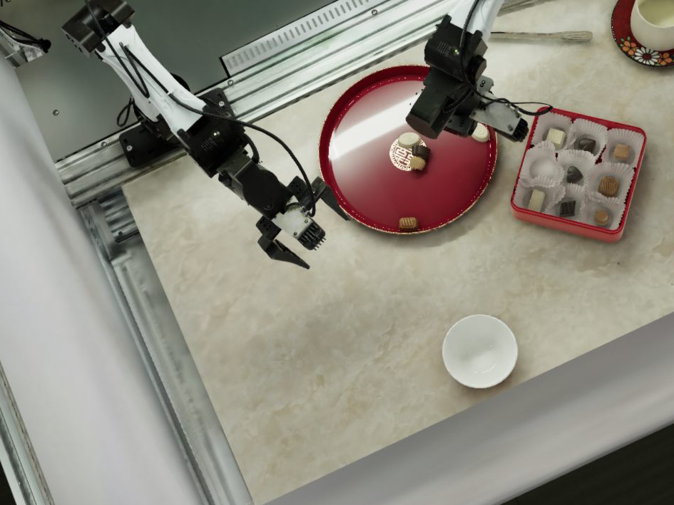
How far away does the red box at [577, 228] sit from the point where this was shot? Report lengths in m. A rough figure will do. The red box at [577, 228] is at a depth of 2.3 m.
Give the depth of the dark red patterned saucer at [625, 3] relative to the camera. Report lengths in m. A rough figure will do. The camera is separated from the dark red patterned saucer at [625, 3] by 2.5 m.
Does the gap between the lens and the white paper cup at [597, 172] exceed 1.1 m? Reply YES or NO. YES.
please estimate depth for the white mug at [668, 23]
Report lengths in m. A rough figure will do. The range from the camera to the white mug at [668, 23] is 2.4 m.
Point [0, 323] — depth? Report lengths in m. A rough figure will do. In camera coordinates, point [0, 323] has a depth of 1.7 m.
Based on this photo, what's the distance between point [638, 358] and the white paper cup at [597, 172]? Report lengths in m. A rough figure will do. The straight-line distance between point [638, 358] and the white paper cup at [597, 172] is 0.8 m.
